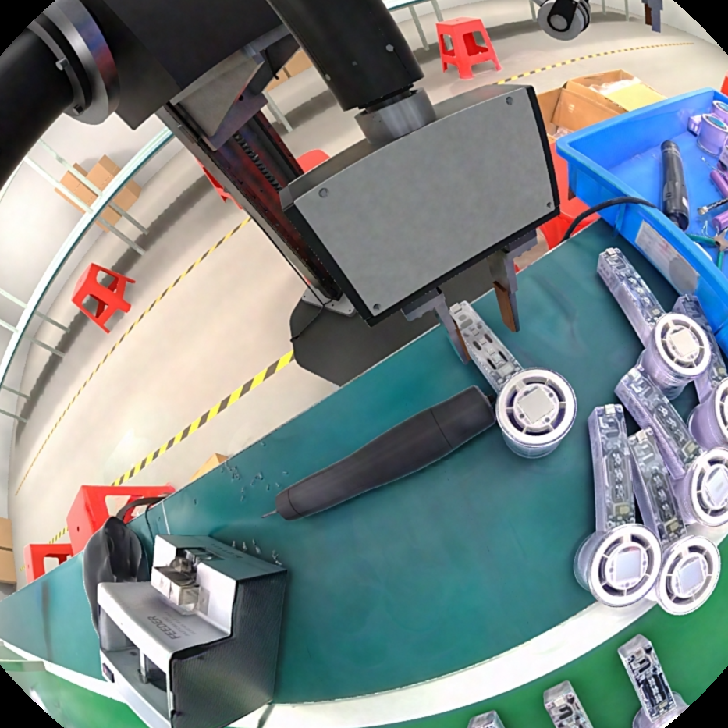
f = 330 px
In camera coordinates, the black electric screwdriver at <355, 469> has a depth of 256 mm.
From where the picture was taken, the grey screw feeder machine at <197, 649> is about 157 mm away.
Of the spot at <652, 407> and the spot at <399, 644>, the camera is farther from the spot at <399, 644>.
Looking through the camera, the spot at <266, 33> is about 198 mm away.
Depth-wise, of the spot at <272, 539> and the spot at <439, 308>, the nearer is the spot at <439, 308>.
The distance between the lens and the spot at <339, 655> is 224 mm.
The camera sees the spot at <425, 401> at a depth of 294 mm.
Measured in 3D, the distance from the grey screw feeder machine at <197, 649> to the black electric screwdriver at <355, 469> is 202 mm.
